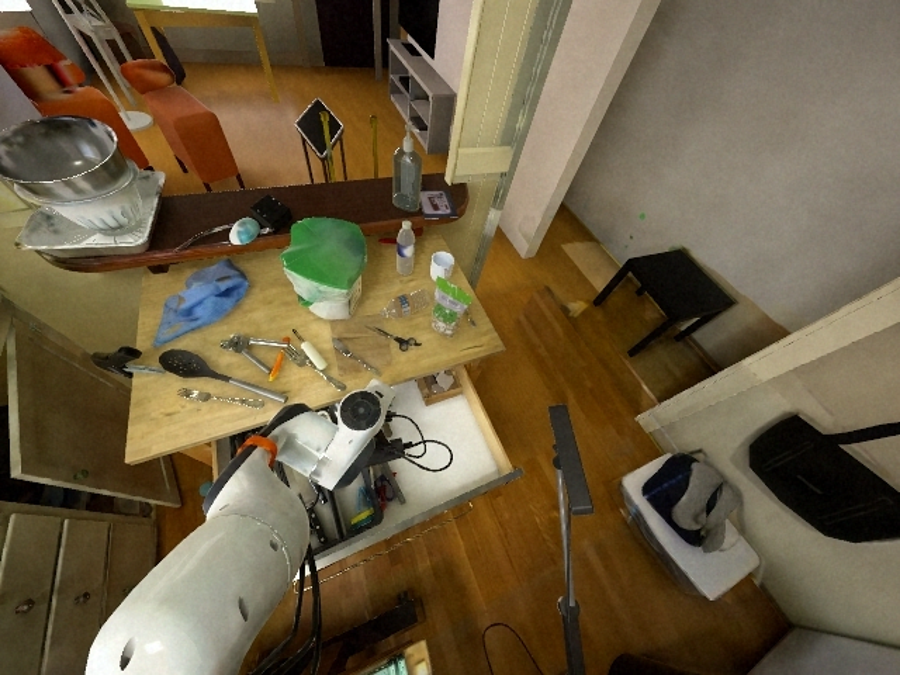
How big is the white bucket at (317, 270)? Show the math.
Real span ≈ 31.0 cm
Edge pixels: (323, 218), (323, 319)
Apparent span = 319 − 218 = 101 px
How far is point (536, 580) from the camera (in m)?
1.495
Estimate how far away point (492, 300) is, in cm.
241.5
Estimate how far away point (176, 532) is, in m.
1.389
